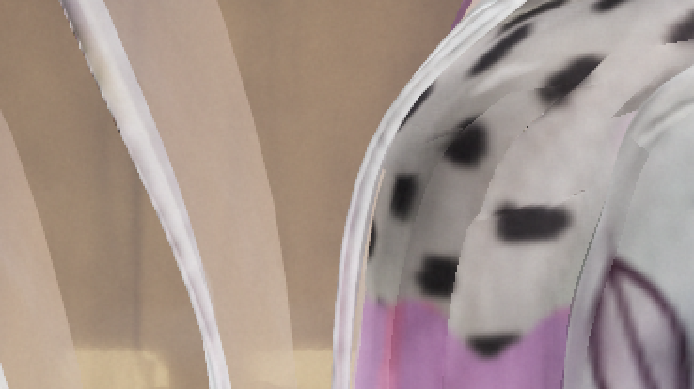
Looking at this photo, what's the depth of pixel [570, 162]?
[A] 11 cm
[B] 23 cm
A
At what distance from the camera does pixel [474, 49] appear?
[A] 12 cm
[B] 7 cm
A
Please report the distance between the lens and pixel [668, 96].
[A] 10 cm
[B] 16 cm
A
Roughly how far is pixel [343, 367] from pixel [668, 96] in the actual scene?
[A] 6 cm
[B] 4 cm
B
Work out how far pixel [343, 367] is from the camera's viewpoint.
[A] 65 cm
[B] 20 cm
[C] 36 cm
[D] 11 cm
D
